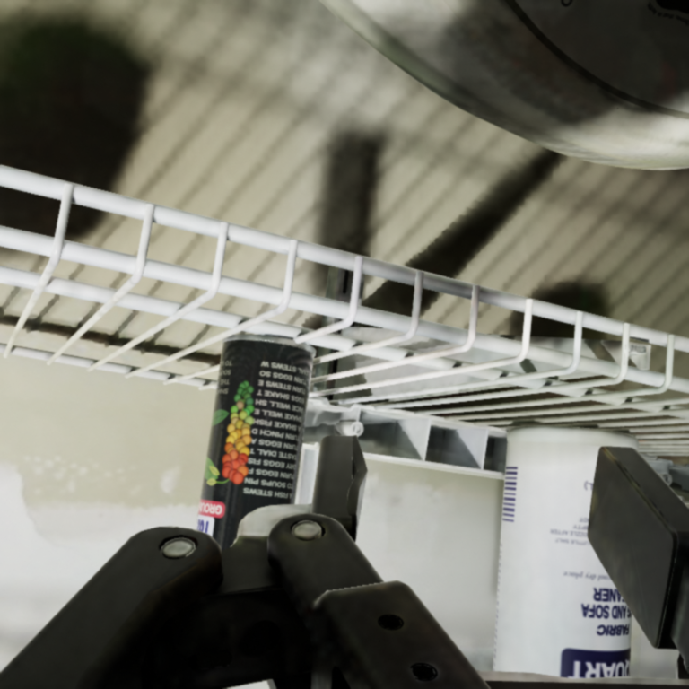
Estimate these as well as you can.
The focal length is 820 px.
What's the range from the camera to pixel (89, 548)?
555 millimetres
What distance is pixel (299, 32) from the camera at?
669 millimetres
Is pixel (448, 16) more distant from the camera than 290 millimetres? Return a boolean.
True
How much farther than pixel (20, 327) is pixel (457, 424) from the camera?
193 millimetres
